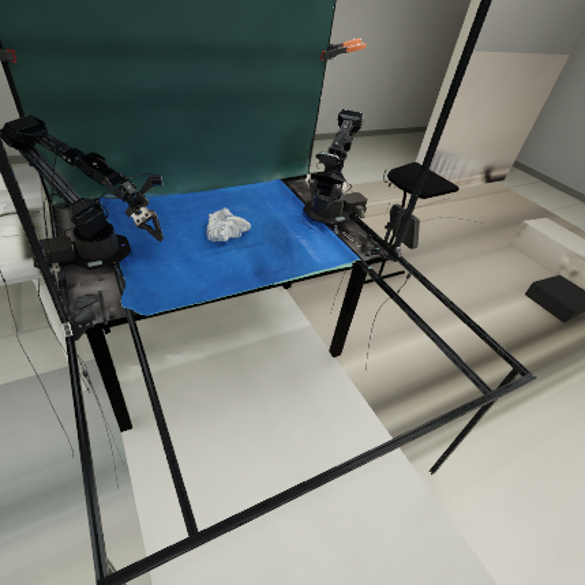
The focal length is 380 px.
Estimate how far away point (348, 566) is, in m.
1.385
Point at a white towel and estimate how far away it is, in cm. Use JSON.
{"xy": [220, 231], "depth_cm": 150.2}
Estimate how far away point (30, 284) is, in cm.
225.5
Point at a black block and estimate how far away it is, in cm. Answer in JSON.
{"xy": [542, 291], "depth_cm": 259.2}
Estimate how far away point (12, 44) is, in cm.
120.5
